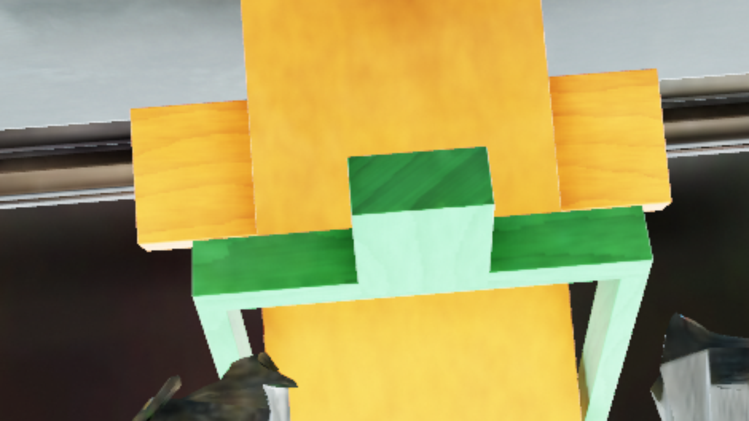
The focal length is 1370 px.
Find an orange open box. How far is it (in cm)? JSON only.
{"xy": [448, 251], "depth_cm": 18.1}
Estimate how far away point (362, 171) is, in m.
0.174
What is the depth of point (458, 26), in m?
0.238
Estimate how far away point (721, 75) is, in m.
0.394
